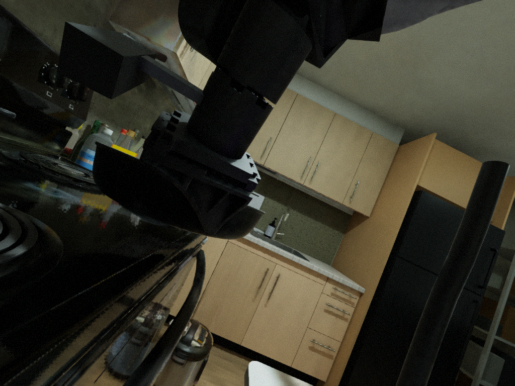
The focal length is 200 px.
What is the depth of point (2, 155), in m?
0.43
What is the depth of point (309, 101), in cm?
191.7
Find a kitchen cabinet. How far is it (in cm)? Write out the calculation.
Pixel: (278, 328)
Edges: (265, 355), (300, 274)
Size in pixels = √((300 − 265)² + (355 − 274)²) = 88 px
True size ≈ 64.0 cm
Distance = focal length × true size / size in pixels = 200 × 64.0 / 88 = 145.5 cm
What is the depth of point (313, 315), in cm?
152.9
